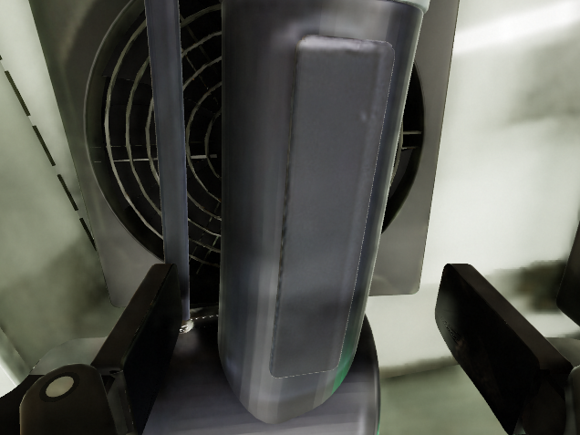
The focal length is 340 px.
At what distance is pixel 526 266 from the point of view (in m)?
0.155

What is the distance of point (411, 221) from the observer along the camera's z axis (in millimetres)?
128

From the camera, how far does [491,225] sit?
14.5cm

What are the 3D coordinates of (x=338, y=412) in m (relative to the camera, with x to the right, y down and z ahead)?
(0.015, 0.061, 0.109)

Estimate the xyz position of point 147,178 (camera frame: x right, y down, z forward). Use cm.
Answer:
(-5.2, -1.4, 12.0)

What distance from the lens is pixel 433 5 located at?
0.328 ft

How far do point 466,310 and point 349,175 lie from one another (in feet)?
0.157

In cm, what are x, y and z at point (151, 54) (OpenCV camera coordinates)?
(-3.1, -3.7, 7.4)

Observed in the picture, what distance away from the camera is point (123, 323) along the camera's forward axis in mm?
73

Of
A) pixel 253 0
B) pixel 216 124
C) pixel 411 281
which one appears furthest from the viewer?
pixel 411 281

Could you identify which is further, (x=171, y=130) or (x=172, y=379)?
(x=172, y=379)

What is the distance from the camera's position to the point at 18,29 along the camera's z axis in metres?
0.106

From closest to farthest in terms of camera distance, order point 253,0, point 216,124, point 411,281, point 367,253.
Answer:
point 253,0, point 367,253, point 216,124, point 411,281

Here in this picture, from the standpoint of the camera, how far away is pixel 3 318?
9.3 cm

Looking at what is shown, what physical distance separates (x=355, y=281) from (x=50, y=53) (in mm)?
112

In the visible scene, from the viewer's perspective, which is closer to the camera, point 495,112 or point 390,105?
point 390,105

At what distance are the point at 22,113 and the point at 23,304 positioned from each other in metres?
0.066

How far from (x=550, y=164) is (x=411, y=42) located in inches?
3.92

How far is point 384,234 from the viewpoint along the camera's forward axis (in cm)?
13.0

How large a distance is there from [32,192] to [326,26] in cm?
11.0

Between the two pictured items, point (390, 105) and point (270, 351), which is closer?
point (390, 105)

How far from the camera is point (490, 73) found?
12.1 centimetres

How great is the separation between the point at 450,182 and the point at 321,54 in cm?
9.4
